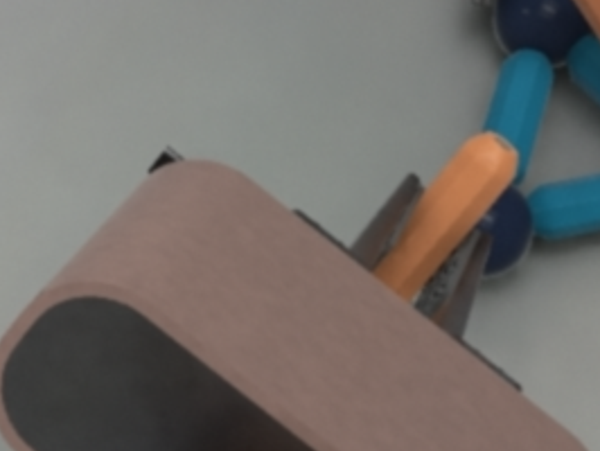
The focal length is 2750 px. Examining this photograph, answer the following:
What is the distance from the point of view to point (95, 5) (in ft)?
3.124

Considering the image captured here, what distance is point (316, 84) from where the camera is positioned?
0.937 meters

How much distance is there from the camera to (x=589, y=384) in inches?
34.91

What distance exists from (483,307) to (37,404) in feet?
0.957

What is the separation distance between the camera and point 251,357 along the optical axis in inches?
24.76

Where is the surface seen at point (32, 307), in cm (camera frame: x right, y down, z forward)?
(-6.1, 1.9, 62.6)

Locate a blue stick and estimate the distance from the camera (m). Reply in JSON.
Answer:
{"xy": [578, 208], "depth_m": 0.887}

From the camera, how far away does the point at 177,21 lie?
0.949 m

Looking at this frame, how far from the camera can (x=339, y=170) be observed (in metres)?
0.923

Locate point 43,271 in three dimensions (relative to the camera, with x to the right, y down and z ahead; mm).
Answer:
(-84, 15, 907)

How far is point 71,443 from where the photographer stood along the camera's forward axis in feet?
2.085

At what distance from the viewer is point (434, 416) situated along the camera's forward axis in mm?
665
